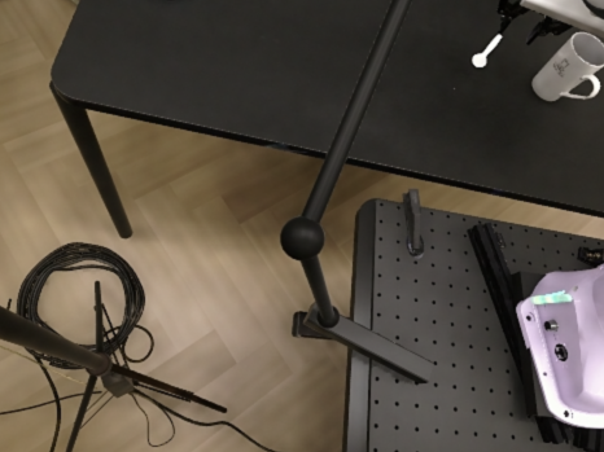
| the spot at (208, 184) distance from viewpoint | 1.547 metres |
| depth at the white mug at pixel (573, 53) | 0.860 metres |
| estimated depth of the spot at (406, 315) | 0.703 metres |
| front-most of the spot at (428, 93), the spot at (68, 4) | the spot at (428, 93) |
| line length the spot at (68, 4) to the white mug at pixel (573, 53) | 1.662 metres |
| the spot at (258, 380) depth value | 1.374 metres |
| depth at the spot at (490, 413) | 0.680 metres |
